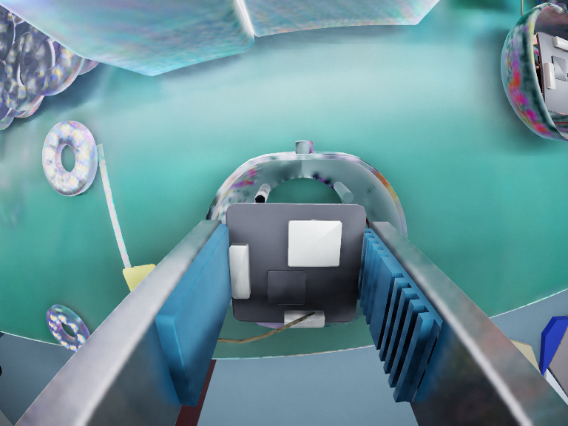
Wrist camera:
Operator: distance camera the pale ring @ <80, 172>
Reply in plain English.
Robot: 0.125 m, roughly.
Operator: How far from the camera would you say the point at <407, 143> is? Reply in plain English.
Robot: Looks like 0.125 m.
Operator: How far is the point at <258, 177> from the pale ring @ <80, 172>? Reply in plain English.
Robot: About 0.095 m, straight-line.
